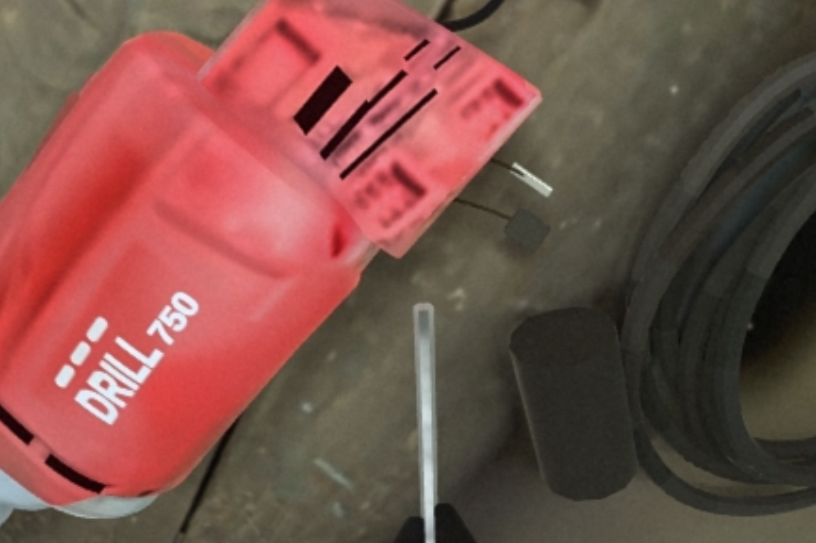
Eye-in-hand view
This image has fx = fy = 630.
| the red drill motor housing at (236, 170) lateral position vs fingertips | left 3.7 cm |
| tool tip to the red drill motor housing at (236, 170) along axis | 2.8 cm |
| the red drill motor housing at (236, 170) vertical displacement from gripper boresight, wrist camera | up 6.0 cm |
